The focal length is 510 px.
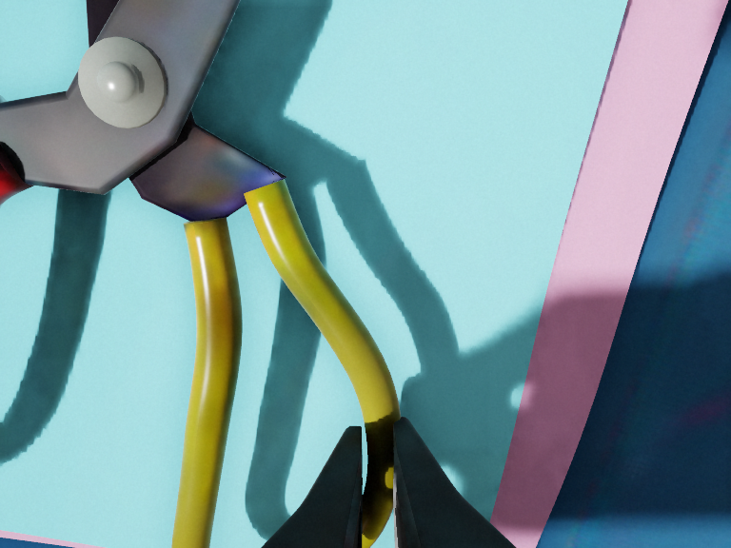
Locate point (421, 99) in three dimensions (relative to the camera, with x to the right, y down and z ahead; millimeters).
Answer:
(12, -37, 107)

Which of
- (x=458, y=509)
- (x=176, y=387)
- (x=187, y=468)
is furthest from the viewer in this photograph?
(x=176, y=387)

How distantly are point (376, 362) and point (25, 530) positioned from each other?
113 mm

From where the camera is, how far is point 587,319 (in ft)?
0.403

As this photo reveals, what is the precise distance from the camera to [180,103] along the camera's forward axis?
89 mm

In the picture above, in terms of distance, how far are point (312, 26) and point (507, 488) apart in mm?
122

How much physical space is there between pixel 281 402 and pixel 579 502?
87mm

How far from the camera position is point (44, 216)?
11.6 cm

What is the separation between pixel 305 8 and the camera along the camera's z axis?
103mm

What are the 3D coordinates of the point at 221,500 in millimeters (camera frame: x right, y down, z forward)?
(-38, 60, 134)

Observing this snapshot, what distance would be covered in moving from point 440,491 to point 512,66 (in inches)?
3.22

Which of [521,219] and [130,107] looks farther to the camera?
[521,219]

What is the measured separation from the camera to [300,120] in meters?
0.110

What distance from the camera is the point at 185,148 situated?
0.307 ft

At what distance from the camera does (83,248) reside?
11.8 centimetres

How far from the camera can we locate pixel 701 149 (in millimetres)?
116

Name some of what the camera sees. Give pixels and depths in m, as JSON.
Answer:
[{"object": "scissors", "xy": [144, 116], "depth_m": 0.088}]

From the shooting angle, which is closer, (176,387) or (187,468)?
(187,468)
